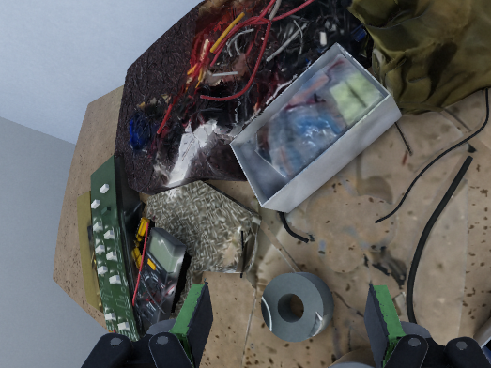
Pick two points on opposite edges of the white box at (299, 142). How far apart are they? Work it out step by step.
Real span ~ 19.0 cm
Endpoints: (251, 186), (372, 76)
Span in pixels = sqrt((372 - 251)**2 + (186 - 76)**2) = 164 px
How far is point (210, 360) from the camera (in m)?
0.377
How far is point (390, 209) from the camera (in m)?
0.311
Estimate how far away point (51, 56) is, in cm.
64.4
